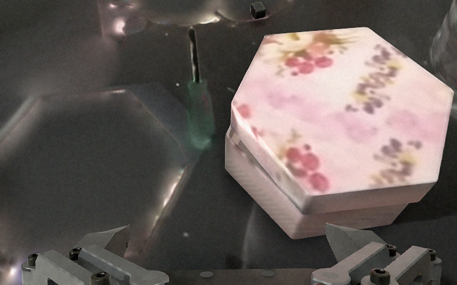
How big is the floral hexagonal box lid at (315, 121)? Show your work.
Real size ≈ 14.4 cm
Edges: (232, 128), (450, 111)
Size in the image = √((450 − 232)² + (128 − 111)²) = 219 px
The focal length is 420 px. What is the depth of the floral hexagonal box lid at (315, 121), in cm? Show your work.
Depth = focal length × real size ÷ size in the image = 420 × 14.4 ÷ 219 = 27.6 cm
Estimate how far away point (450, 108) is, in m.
0.28
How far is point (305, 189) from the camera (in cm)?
24.4
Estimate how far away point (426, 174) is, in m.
0.25
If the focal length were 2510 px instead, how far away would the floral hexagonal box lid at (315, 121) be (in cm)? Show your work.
Depth = focal length × real size ÷ size in the image = 2510 × 14.4 ÷ 219 = 165.0 cm
